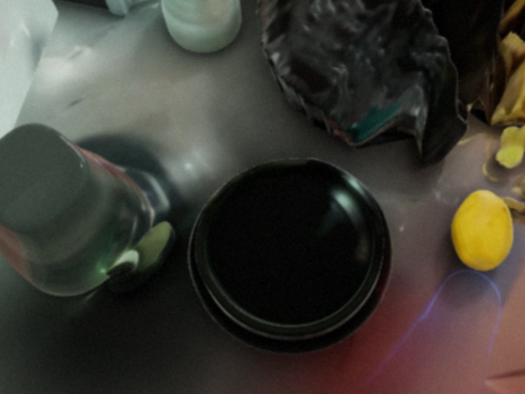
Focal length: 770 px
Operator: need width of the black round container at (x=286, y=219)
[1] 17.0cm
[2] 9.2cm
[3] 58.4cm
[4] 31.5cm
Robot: 1
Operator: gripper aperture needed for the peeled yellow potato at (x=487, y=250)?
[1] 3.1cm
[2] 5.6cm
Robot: 2
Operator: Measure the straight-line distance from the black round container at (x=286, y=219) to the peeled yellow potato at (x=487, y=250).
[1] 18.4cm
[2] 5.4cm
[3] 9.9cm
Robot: 1
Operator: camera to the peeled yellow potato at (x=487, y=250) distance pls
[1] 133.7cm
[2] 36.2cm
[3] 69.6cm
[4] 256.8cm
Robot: 3
